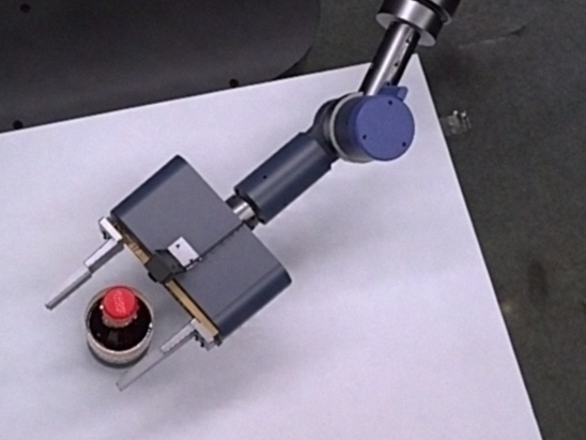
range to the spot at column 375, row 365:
1.2m
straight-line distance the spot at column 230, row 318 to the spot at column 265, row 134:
0.3m
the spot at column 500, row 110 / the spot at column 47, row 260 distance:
1.1m
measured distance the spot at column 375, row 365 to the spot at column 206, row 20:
0.6m
